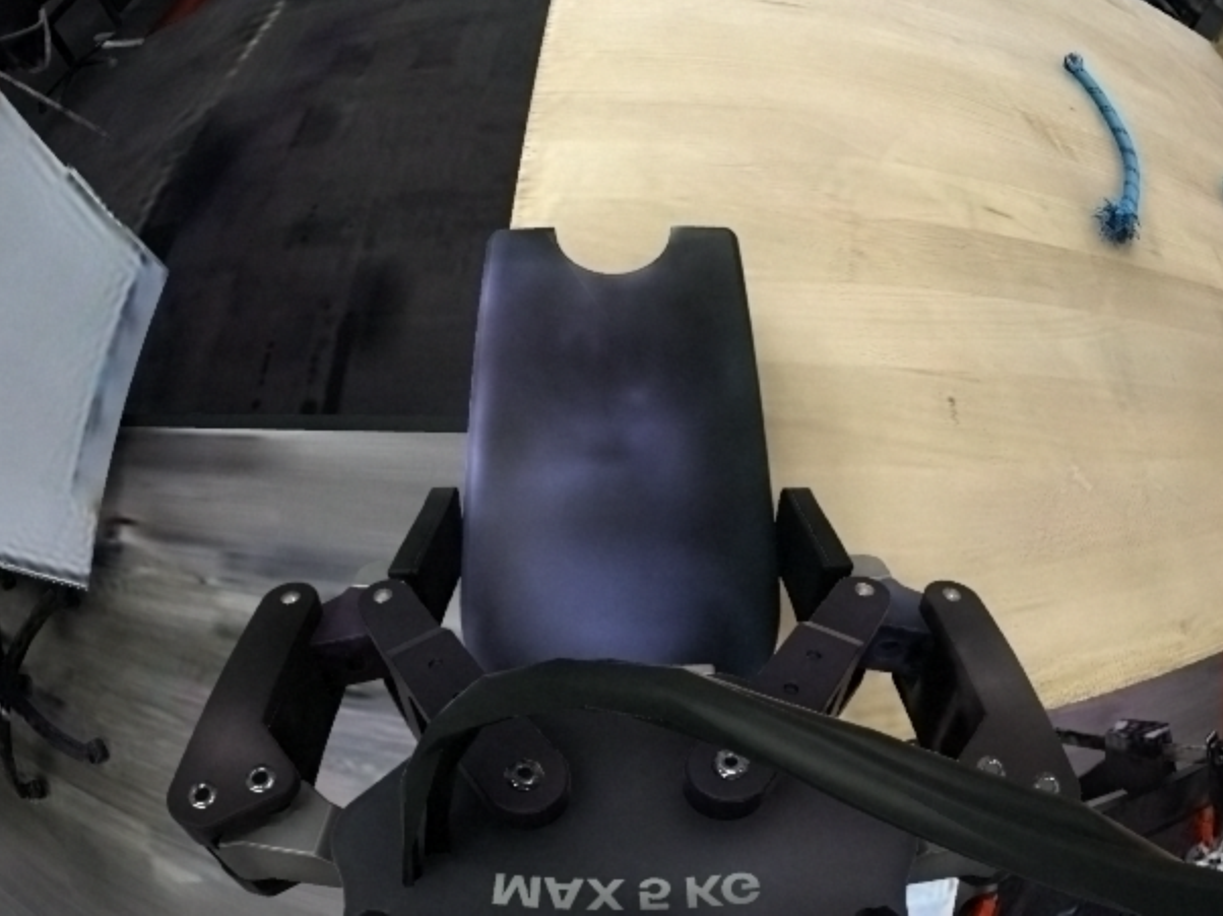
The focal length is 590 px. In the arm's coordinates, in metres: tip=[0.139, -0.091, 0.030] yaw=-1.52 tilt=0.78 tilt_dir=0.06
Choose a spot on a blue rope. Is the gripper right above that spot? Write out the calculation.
Blue rope: pixel (1120, 228)
Where the gripper would land: (618, 526)
Gap right in the picture ≈ 0.317 m
Gap up in the picture ≈ 0.168 m
Picture right, in the arm's axes = (cos(yaw), sin(yaw)) = (cos(-1.52), sin(-1.52)) = (0.051, -0.999)
Picture up, in the arm's axes = (-sin(yaw), cos(yaw)) = (0.999, 0.051)
Move = gap right · picture right + gap up · picture up = 0.317 · (0.051, -0.999) + 0.168 · (0.999, 0.051) = (0.184, -0.308) m
Target = tip + move = (0.139, -0.091) + (0.184, -0.308) = (0.323, -0.399) m
Length of the move = √(0.184² + (-0.308)²) = 0.359 m
Lined up (within 0.02 m)? 0.359 ≥ 0.02, so no
